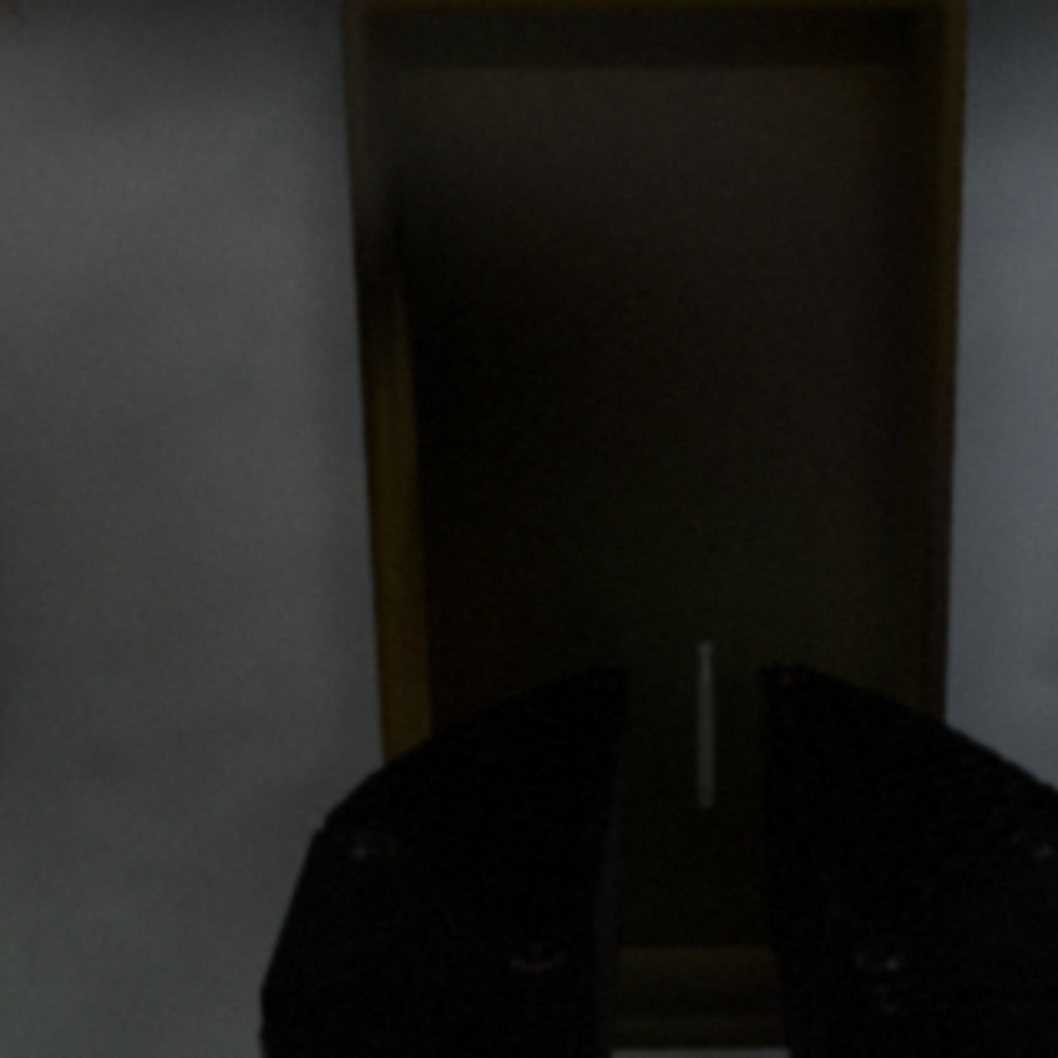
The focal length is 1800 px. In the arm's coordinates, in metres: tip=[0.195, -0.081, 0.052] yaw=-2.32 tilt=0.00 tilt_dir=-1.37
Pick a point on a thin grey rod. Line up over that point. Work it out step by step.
Thin grey rod: at (709, 745)
Where the gripper would land: (693, 709)
Offset right in the image ≈ 0.003 m
Offset up in the image ≈ -0.004 m
Image right, in the arm's axes = (cos(yaw), sin(yaw)) = (cos(-2.32), sin(-2.32)) = (-0.681, -0.732)
Image up, in the arm's axes = (-sin(yaw), cos(yaw)) = (0.732, -0.681)
Move = offset right × image right + offset up × image up = 0.003 × (-0.681, -0.732) + (-0.004) × (0.732, -0.681) = (-0.005, 0.001) m
Target = tip + move = (0.195, -0.081) + (-0.005, 0.001) = (0.190, -0.080) m
Length of the move = √((-0.005)² + 0.001²) = 0.005 m
Already lined up (within 0.02 m)? 0.005 < 0.02, so yes
